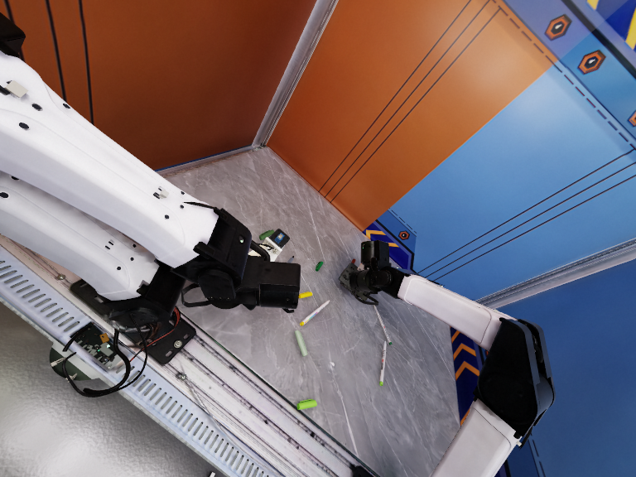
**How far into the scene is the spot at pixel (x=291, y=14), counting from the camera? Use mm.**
611

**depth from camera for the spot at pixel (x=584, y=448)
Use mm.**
512

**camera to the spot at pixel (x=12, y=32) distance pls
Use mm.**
151

